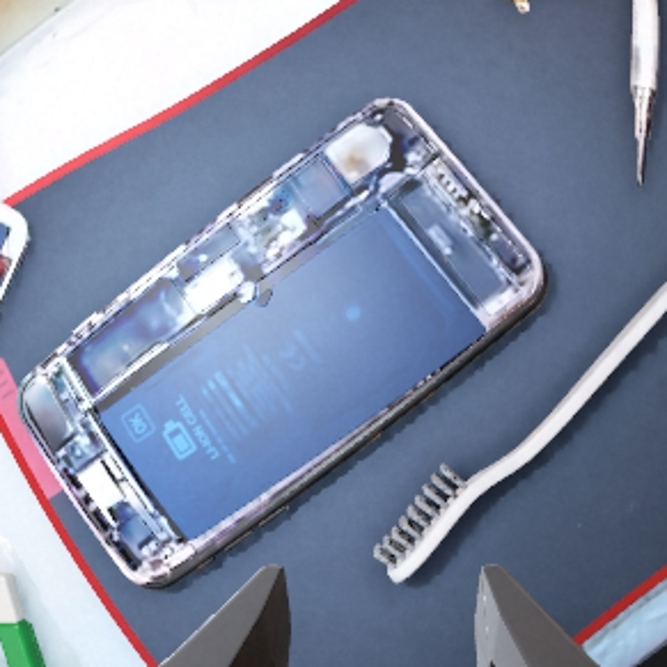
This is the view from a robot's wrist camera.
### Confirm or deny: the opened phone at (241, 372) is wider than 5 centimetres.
Yes

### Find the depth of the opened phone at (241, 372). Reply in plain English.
The camera is separated from the opened phone at (241, 372) by 17.6 centimetres.

